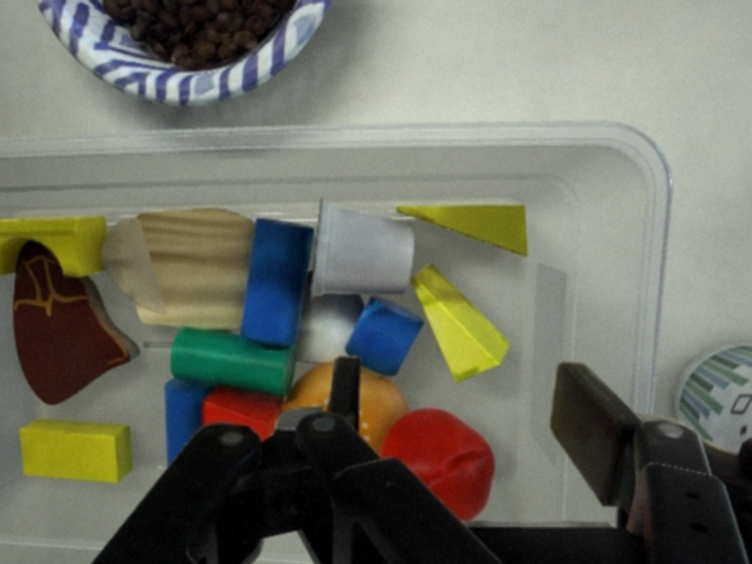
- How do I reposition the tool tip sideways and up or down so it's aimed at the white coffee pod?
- Left 1.3 centimeters, up 0.7 centimeters.
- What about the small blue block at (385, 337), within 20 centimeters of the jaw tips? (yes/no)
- Yes.
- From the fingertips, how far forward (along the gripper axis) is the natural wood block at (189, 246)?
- Around 14.2 centimeters.
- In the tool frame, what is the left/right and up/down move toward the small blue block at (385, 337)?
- Left 1.0 centimeters, down 2.9 centimeters.
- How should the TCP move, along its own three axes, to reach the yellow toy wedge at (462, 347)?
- Right 2.5 centimeters, down 3.1 centimeters, forward 10.1 centimeters.
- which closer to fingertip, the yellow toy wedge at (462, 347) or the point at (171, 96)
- The yellow toy wedge at (462, 347).
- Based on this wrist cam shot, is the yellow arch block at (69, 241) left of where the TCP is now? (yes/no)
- Yes.
